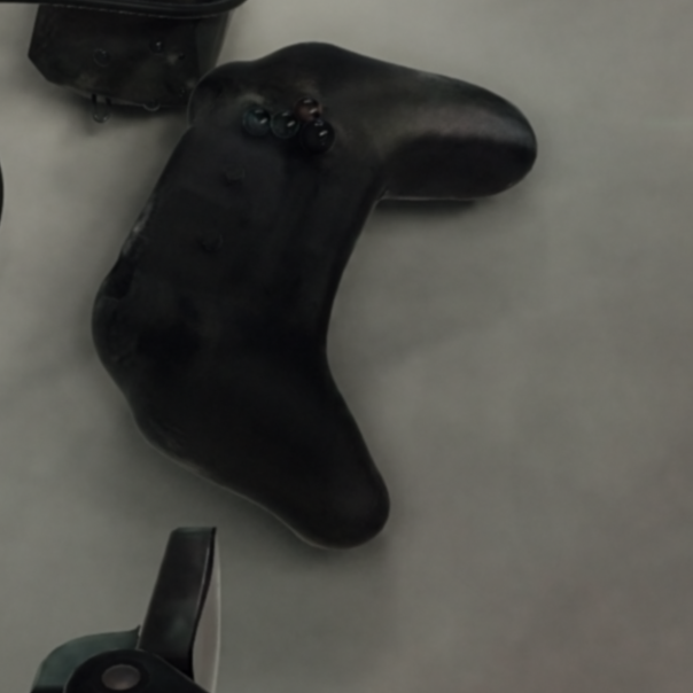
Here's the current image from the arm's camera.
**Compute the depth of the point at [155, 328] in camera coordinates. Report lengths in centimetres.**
28.4

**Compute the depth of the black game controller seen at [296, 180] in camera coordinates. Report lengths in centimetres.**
30.6

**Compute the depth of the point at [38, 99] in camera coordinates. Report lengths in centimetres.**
36.9

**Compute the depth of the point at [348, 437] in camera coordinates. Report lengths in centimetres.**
28.4

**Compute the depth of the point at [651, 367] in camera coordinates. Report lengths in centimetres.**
32.6

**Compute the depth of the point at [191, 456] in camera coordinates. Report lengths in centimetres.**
28.6

